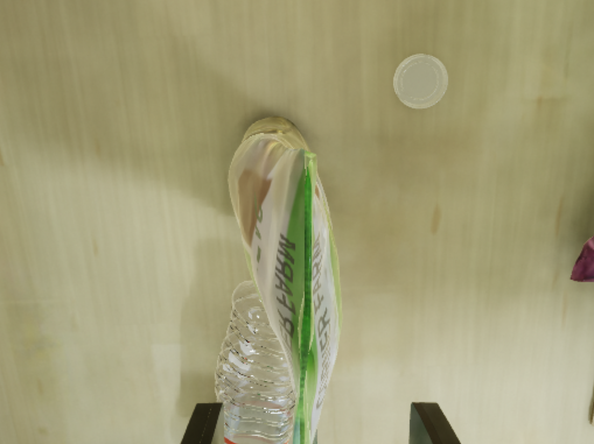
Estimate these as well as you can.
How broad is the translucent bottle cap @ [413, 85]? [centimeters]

Approximately 2.9cm.

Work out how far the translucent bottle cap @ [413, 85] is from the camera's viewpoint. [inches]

Approximately 13.8in.

